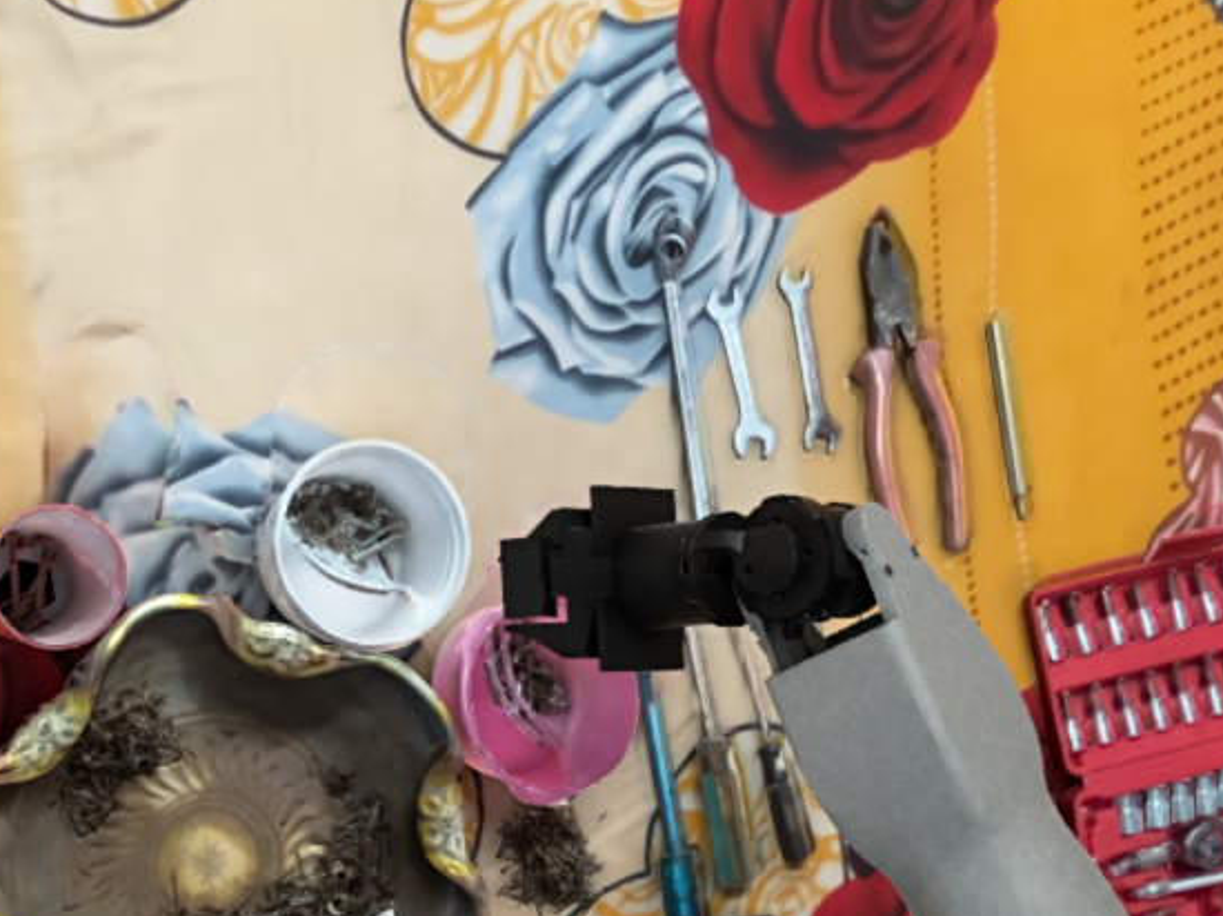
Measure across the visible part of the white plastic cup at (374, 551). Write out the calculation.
Physical span ≈ 11.7 cm
Edge pixels: (287, 487), (451, 607)
Span in the image = √((451 − 287)² + (607 − 487)²) = 203 px
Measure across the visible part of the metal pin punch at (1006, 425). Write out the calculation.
Physical span ≈ 13.1 cm
Edge pixels: (990, 320), (1022, 522)
Span in the image = √((1022 − 990)² + (522 − 320)²) = 205 px
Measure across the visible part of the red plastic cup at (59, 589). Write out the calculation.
Physical span ≈ 7.6 cm
Edge pixels: (0, 530), (102, 632)
Span in the image = √((102 − 0)² + (632 − 530)²) = 144 px
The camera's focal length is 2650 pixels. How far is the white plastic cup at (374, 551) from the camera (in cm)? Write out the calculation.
Depth = focal length × physical span ÷ span in the image = 2650 × 11.7 ÷ 203 = 152.7 cm
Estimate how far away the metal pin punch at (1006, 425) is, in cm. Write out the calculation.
Depth = focal length × physical span ÷ span in the image = 2650 × 13.1 ÷ 205 = 169.3 cm
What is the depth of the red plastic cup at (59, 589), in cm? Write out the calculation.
Depth = focal length × physical span ÷ span in the image = 2650 × 7.6 ÷ 144 = 139.9 cm
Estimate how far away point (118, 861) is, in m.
1.512
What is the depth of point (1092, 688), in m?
1.709
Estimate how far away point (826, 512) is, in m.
1.348
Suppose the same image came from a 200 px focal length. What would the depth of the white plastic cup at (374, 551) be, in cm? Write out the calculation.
Depth = focal length × physical span ÷ span in the image = 200 × 11.7 ÷ 203 = 11.5 cm
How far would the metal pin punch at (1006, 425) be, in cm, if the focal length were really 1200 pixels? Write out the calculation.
Depth = focal length × physical span ÷ span in the image = 1200 × 13.1 ÷ 205 = 76.7 cm
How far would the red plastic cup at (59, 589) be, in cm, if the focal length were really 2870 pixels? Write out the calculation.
Depth = focal length × physical span ÷ span in the image = 2870 × 7.6 ÷ 144 = 151.5 cm
